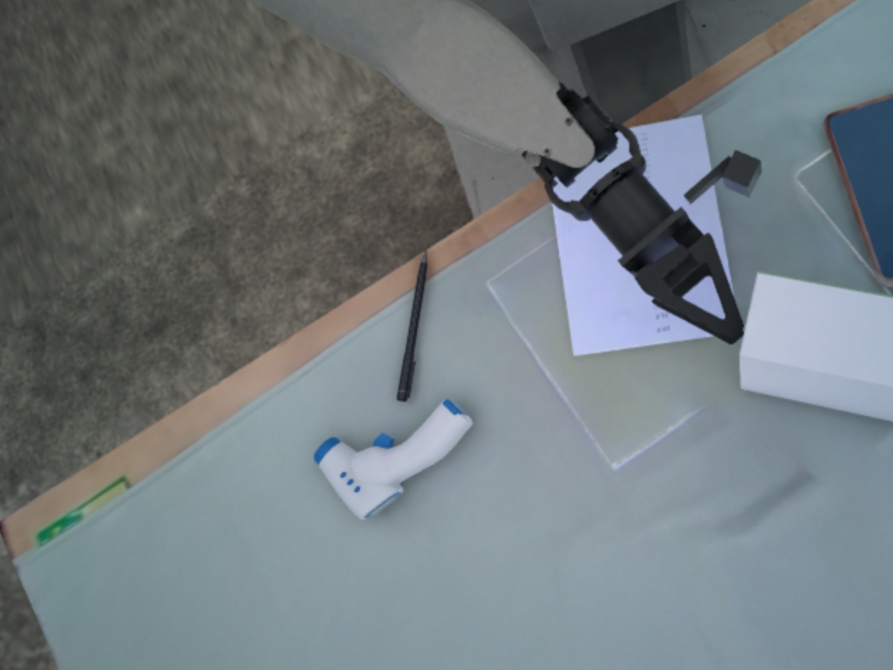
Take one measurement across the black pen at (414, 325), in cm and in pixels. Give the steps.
True size ≈ 14.7 cm
Endpoints: (402, 401), (427, 254)
Size in pixels = sqrt((427 - 402)^2 + (401 - 254)^2) = 149 px
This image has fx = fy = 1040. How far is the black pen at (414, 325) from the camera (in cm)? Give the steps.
Distance = focal length * true size / size in pixels = 1040 * 14.7 / 149 = 102.6 cm
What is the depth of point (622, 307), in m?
0.972
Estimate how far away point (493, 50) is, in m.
0.816
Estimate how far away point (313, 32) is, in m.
0.817
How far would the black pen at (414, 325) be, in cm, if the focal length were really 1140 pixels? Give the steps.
Distance = focal length * true size / size in pixels = 1140 * 14.7 / 149 = 112.5 cm
